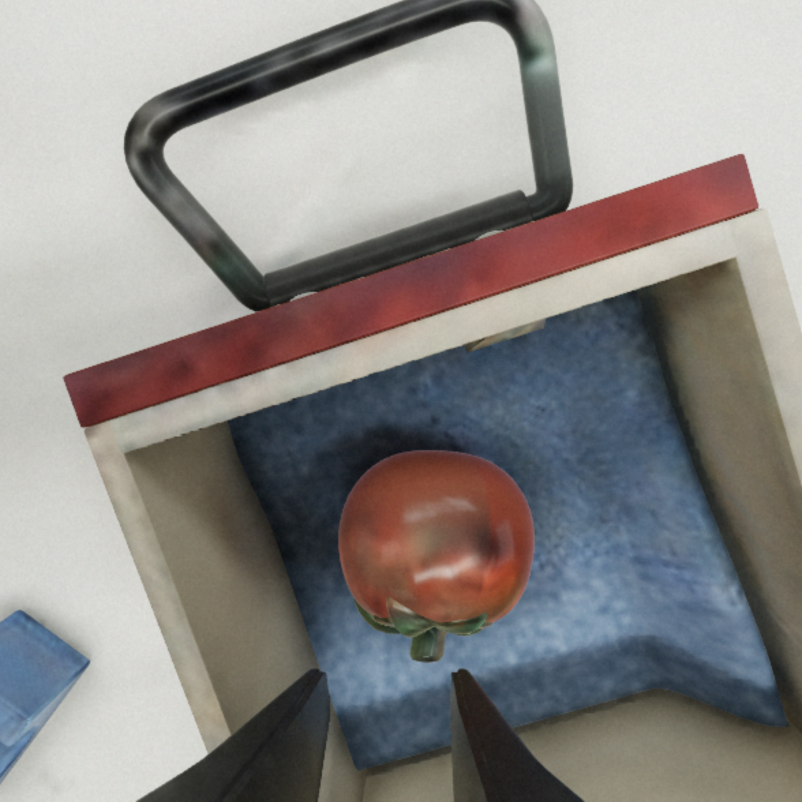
Along where the gripper points, the separation between its tips and point <337, 700> is 0.03 meters.
For the fingertips to be even with point <116, 360>, the arm must advance 0.02 meters.
The up/down move of the end effector in its own frame that lines it up with the red tomato is 0.02 meters up.
To point right at point <337, 700>, the image-frame shift for the gripper is down.
The side of the gripper that point <116, 360> is on is the left.
From the end effector fingertips to point <355, 580> it is 0.02 meters.
